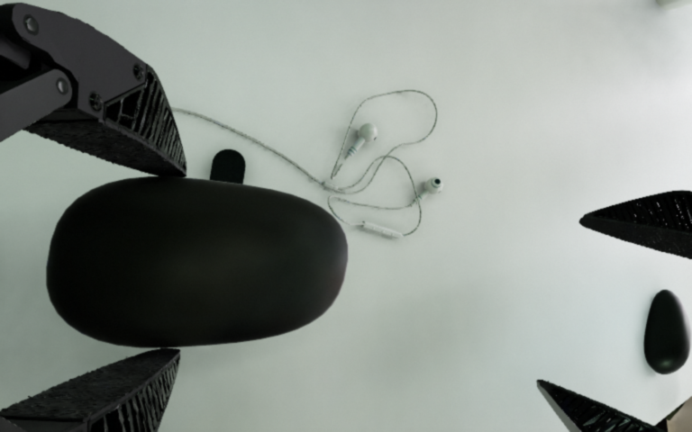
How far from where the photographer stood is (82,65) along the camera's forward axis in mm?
114

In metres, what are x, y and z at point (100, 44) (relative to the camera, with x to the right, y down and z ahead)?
(-0.066, -0.046, 0.121)

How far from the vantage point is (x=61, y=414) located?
0.381 feet

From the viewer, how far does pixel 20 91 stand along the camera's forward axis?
95 millimetres

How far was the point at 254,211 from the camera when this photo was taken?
0.591 feet

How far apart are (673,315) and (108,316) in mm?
638

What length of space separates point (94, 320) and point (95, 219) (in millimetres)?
38

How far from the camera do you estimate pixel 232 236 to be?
0.175 m

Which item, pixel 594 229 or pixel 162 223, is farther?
pixel 594 229

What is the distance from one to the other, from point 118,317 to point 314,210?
8.5 centimetres

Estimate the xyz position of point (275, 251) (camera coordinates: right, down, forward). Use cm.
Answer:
(-2.9, 1.4, 18.1)

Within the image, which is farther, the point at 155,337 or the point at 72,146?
the point at 155,337

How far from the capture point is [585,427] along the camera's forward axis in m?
0.207

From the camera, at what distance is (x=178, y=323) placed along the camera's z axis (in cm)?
17.2

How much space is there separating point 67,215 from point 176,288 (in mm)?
49

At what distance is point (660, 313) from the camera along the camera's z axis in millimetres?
564

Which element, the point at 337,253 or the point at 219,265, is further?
the point at 337,253
